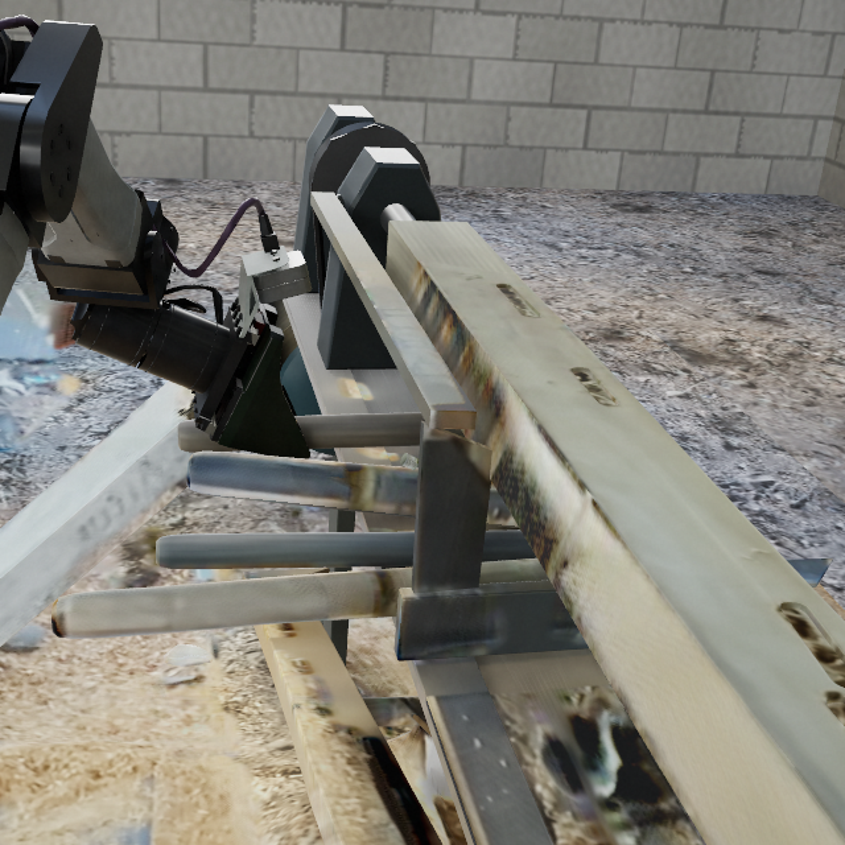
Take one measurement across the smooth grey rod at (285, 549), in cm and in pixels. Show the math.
Actual size: about 2.5 cm
Edges: (285, 533), (285, 567)
Size in the image = 567 - 533 = 34 px
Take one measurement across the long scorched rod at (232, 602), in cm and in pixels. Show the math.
Actual size: about 3.0 cm
Edges: (231, 581), (234, 626)
Size in the image = sqrt((234 - 231)^2 + (626 - 581)^2) = 45 px
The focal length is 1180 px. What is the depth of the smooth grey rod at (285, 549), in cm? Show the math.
Distance from the camera = focal length * actual size / size in the image = 1180 * 2.5 / 34 = 86.8 cm
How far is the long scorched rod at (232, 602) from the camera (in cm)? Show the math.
Distance from the camera = focal length * actual size / size in the image = 1180 * 3.0 / 45 = 78.7 cm
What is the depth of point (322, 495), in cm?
90.0
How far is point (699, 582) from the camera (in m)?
0.500
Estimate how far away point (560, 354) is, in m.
0.741
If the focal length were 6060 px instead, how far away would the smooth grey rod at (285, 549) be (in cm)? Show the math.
Distance from the camera = focal length * actual size / size in the image = 6060 * 2.5 / 34 = 445.6 cm
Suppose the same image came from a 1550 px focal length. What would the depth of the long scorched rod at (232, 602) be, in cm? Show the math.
Distance from the camera = focal length * actual size / size in the image = 1550 * 3.0 / 45 = 103.3 cm
